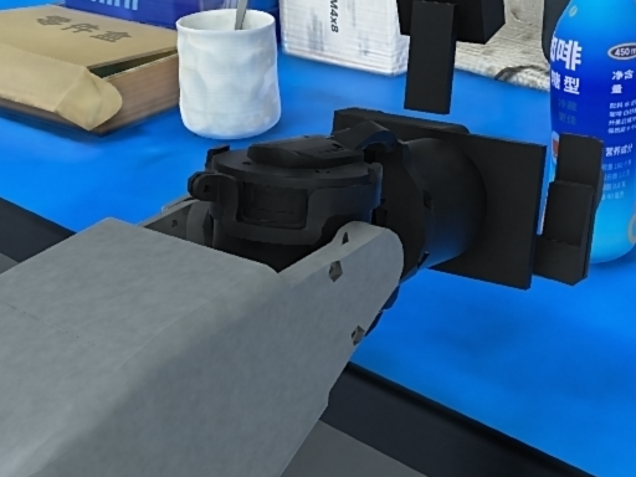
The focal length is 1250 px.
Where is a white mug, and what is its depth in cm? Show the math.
Position in the image: (220, 95)
Endpoints: (179, 76), (276, 71)
Size in the image = sqrt((276 - 179)^2 + (76 - 71)^2) = 97 px
Actual size ≈ 8.0 cm
Distance = focal length * actual size / size in the image = 1250 * 8.0 / 97 = 103.1 cm
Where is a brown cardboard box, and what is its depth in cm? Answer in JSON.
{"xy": [40, 57], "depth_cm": 105.1}
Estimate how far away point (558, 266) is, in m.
0.56
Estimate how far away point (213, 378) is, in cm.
39.2
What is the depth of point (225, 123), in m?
1.02
